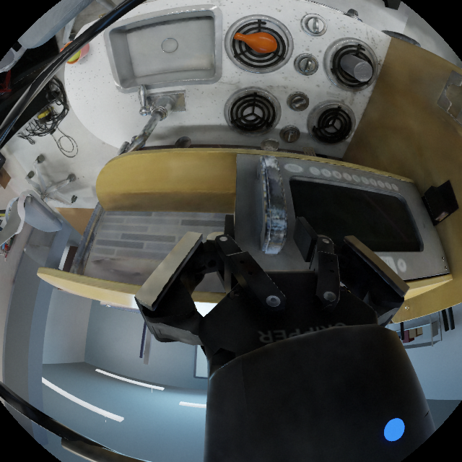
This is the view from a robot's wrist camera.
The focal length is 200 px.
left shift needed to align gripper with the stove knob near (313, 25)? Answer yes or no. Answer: no
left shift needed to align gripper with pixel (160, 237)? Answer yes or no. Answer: yes
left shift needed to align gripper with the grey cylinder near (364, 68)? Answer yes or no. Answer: no
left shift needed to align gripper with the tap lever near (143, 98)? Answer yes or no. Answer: yes
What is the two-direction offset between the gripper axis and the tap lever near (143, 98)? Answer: left: 22.1 cm, then up: 16.1 cm
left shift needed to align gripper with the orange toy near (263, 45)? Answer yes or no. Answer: no
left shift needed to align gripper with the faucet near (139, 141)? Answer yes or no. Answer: yes
